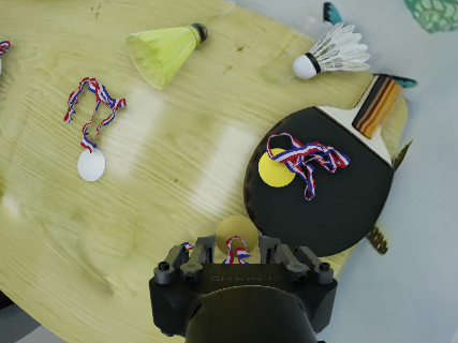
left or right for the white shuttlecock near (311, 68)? right
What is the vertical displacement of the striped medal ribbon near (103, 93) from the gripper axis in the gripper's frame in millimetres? 152 mm up
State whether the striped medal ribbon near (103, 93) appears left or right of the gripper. left
